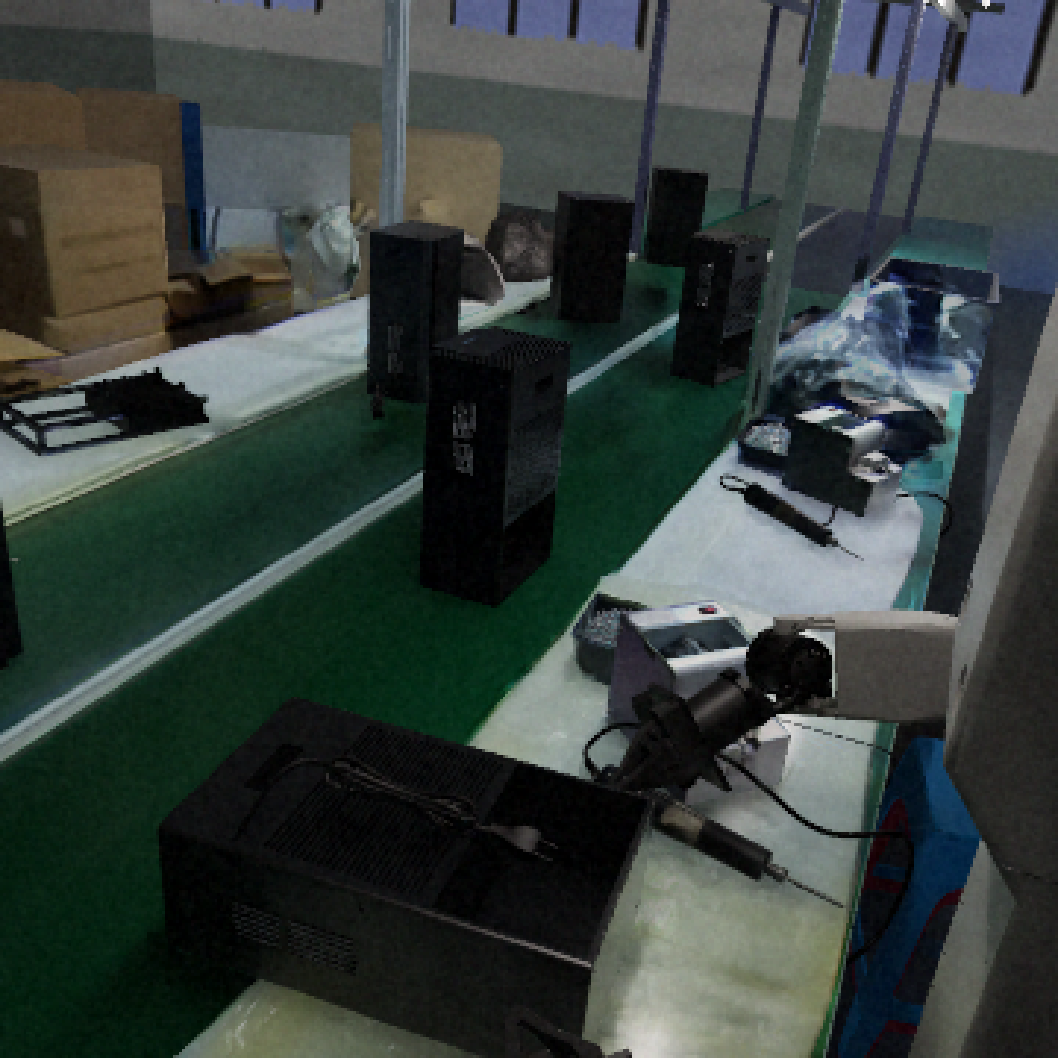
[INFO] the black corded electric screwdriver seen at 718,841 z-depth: 1.0 m
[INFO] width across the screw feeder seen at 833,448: 0.2 m
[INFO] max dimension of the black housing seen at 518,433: 0.4 m
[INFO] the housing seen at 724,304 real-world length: 0.4 m
